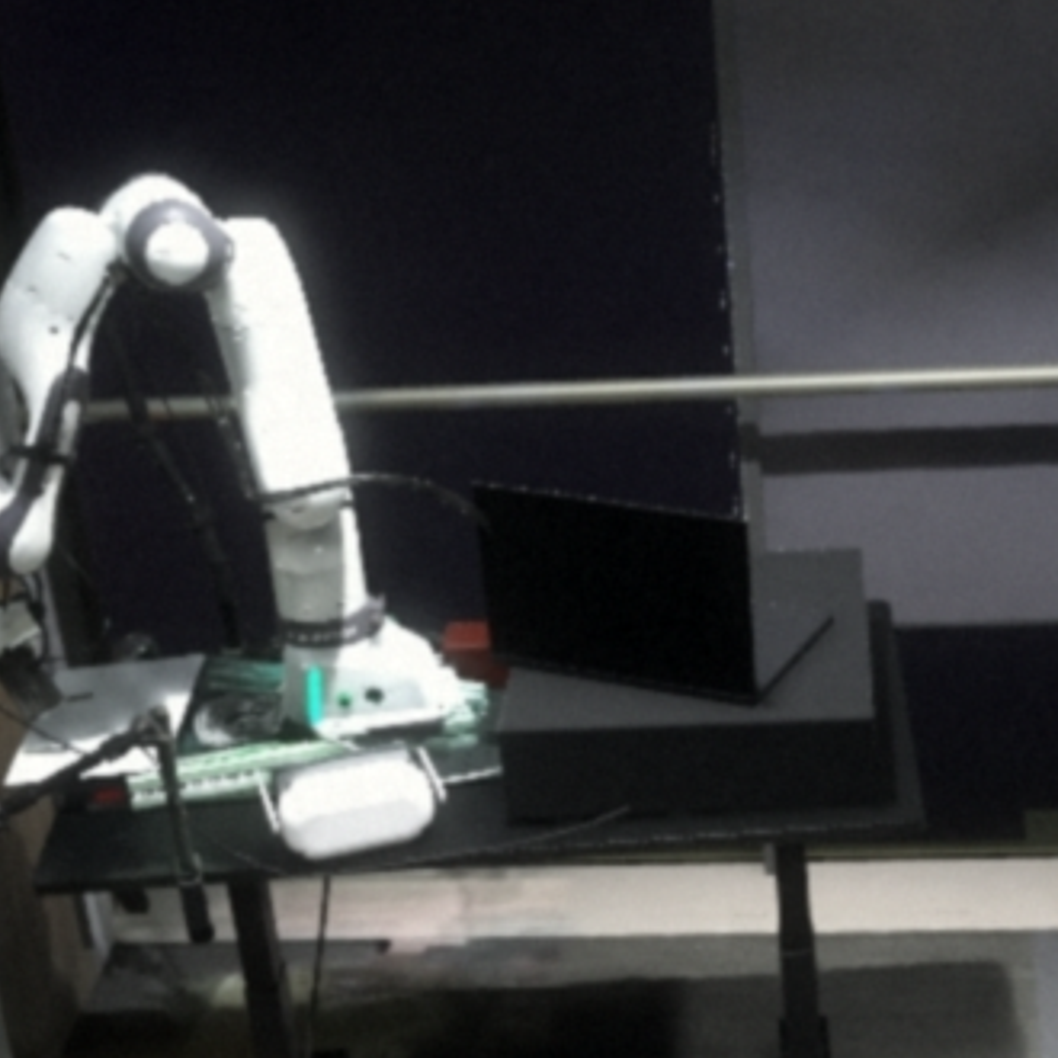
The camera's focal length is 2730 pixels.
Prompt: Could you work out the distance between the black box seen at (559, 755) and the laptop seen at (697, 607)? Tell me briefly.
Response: About 0.8 feet.

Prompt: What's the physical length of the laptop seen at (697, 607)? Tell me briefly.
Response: Roughly 1.4 feet.

